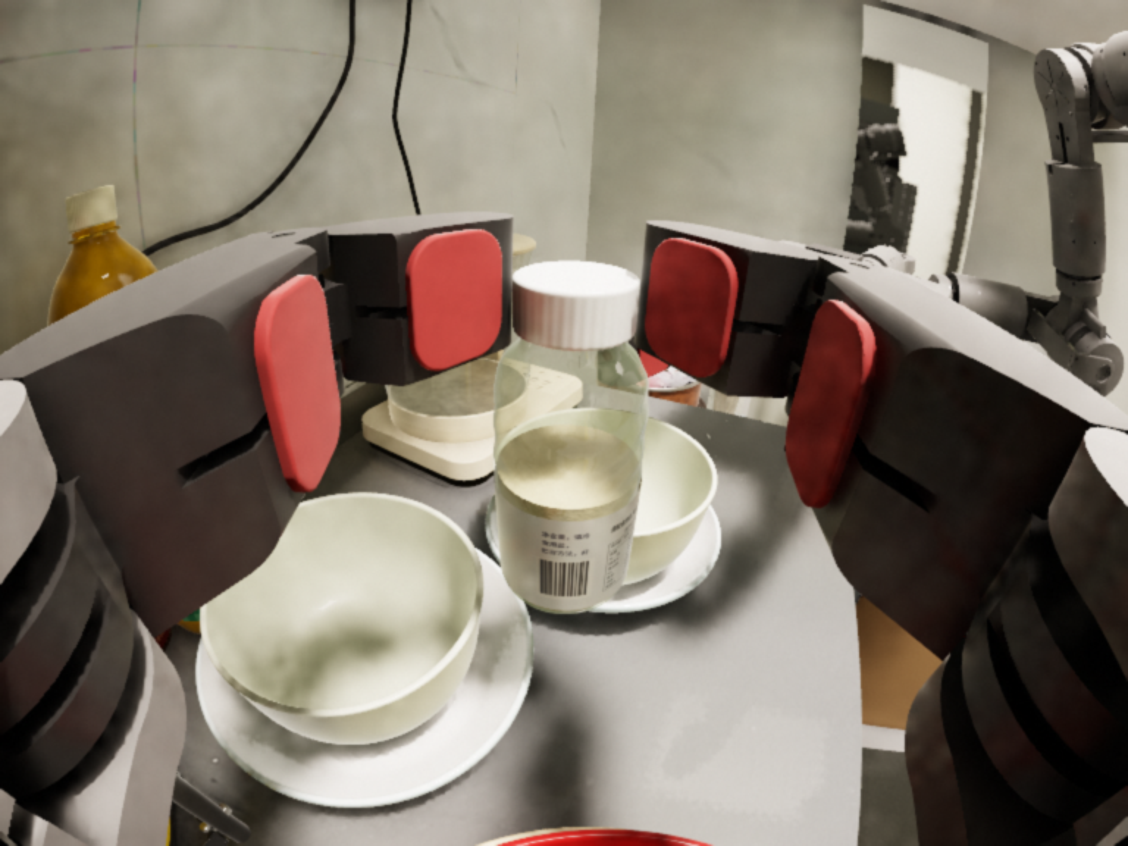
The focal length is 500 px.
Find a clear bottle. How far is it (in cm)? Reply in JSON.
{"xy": [551, 538], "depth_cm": 16.1}
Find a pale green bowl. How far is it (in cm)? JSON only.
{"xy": [369, 667], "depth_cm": 25.1}
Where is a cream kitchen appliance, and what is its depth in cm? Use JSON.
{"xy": [470, 464], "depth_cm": 42.0}
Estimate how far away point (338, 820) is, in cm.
17.8
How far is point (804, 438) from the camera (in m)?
0.086
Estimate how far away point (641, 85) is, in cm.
89.0
